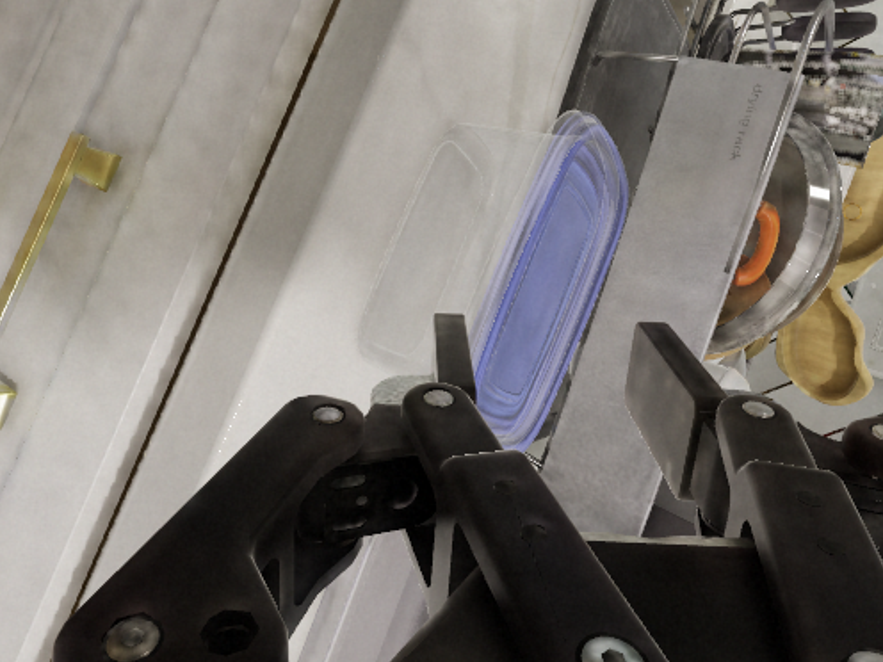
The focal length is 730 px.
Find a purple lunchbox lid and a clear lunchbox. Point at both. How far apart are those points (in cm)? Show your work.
Purple lunchbox lid: at (515, 312), depth ≈ 32.2 cm
Clear lunchbox: at (488, 193), depth ≈ 32.0 cm
Offset across the image ≈ 5.4 cm
Depth offset = 32.2 − 32.0 = 0.2 cm
Straight-line distance = √(offset across the image² + depth offset²) = √(5.4² + 0.2²) = 5.4 cm
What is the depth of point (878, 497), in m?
0.11
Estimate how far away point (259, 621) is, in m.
0.08
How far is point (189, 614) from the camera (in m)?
0.08
